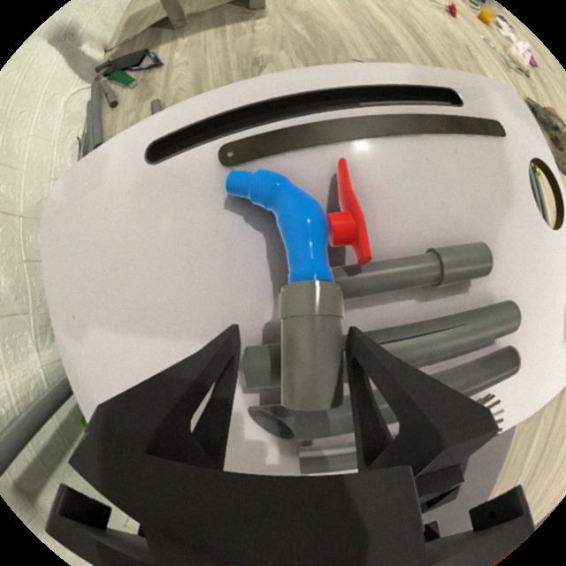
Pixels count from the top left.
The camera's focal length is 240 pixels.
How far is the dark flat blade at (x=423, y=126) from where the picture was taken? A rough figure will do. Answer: Approximately 6 in
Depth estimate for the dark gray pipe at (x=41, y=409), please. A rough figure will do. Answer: Approximately 8 in
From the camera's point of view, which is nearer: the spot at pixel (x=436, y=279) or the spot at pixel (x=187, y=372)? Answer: The spot at pixel (x=187, y=372)
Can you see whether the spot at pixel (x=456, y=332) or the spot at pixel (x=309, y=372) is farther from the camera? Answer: The spot at pixel (x=456, y=332)
